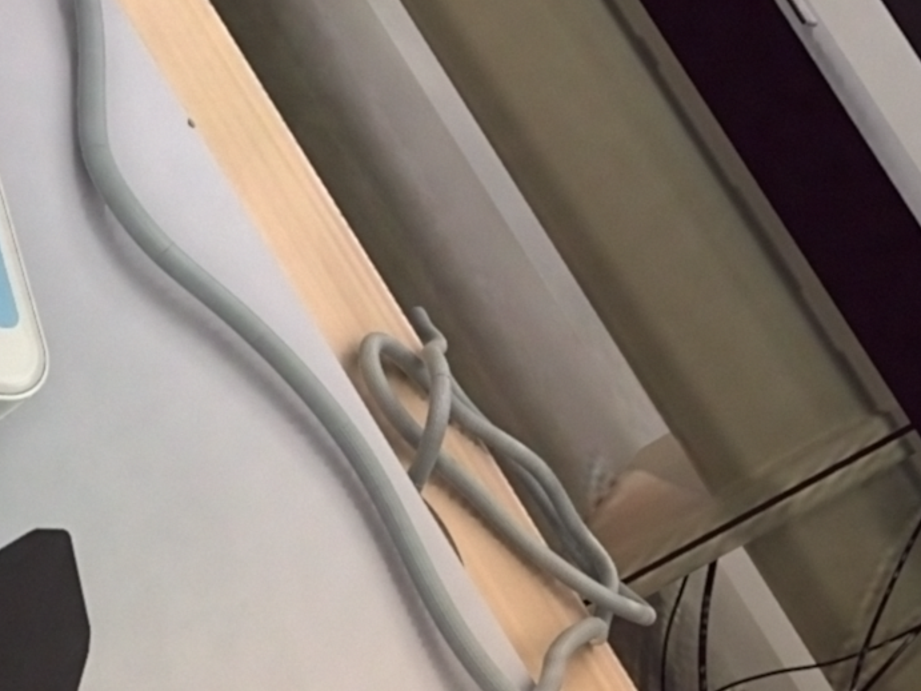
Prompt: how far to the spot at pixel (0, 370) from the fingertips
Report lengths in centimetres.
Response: My estimate: 16.0 centimetres.

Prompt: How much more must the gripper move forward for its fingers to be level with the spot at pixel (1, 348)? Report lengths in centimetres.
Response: About 11.1 centimetres along the axis.

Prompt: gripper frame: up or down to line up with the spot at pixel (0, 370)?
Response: Go down.

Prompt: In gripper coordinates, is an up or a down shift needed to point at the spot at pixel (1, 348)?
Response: It's down in the gripper's frame.

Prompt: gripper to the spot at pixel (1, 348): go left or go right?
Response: I'm going with left.

